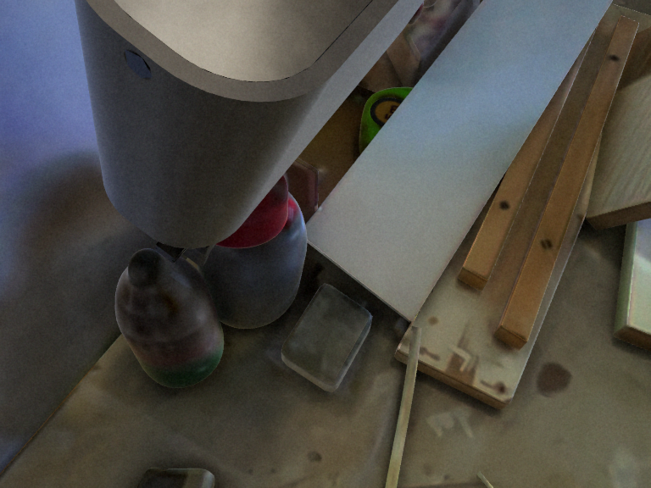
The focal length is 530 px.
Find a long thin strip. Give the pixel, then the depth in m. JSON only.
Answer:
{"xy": [403, 414], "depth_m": 0.327}

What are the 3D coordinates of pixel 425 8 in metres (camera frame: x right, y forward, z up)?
(0.091, 0.482, 0.215)

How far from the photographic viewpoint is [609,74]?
0.46 meters

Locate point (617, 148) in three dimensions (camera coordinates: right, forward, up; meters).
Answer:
(0.236, 0.425, 0.077)

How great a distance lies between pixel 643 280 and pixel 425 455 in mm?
200

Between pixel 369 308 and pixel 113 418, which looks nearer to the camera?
pixel 113 418

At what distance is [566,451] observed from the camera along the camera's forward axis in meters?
0.33

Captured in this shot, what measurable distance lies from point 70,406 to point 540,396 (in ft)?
1.00

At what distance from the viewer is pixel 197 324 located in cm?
29.4

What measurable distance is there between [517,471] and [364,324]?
0.13m

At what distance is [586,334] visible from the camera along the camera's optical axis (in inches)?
14.59

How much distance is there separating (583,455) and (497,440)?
0.175 ft

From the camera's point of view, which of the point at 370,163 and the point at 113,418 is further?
the point at 370,163

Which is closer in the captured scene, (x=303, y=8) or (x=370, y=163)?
(x=303, y=8)

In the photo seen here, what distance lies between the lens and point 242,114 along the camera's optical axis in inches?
3.37

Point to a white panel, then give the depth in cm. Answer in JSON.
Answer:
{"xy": [433, 187], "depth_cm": 38.3}

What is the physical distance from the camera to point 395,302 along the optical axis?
1.146 feet

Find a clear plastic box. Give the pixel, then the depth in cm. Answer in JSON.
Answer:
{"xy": [332, 324], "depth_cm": 34.8}

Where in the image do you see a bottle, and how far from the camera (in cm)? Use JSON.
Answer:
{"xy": [185, 345], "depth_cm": 29.7}

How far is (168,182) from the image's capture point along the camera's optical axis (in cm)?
11.3

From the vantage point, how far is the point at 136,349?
298 mm
